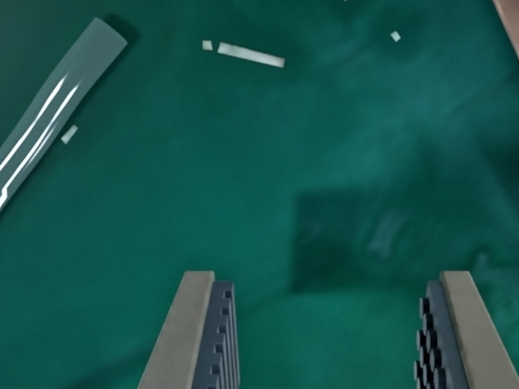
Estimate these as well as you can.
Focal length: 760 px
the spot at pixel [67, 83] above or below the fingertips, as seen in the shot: above
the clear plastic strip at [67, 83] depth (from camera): 11.8cm
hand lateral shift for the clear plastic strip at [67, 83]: left 4.0cm
